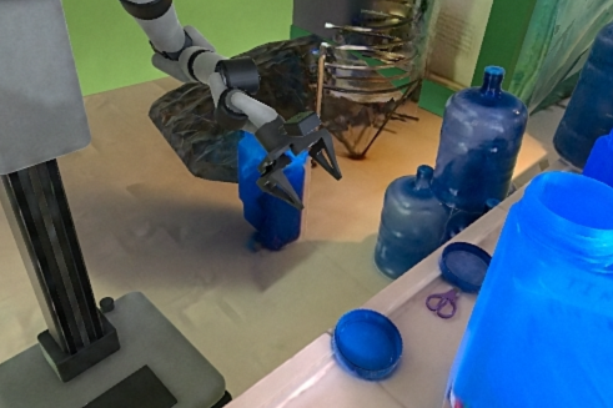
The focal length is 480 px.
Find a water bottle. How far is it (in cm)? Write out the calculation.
Location: (487, 170)
Edge pixels: (462, 210), (493, 83)
Size in pixels = sqrt((493 - 462)^2 + (210 - 83)^2) = 131 px
Real size ≈ 42.4 cm
Depth = focal length * real size / size in pixels = 480 * 42.4 / 131 = 155.4 cm
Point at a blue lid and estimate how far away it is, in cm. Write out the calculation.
Location: (371, 347)
Edge pixels: (334, 327), (399, 359)
Size in pixels = sqrt((399 - 334)^2 + (359 - 327)^2) = 72 px
Real size ≈ 11.9 cm
Depth = focal length * real size / size in pixels = 480 * 11.9 / 72 = 79.3 cm
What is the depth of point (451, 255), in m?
1.034
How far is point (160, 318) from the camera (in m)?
1.434
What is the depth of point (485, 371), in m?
0.578
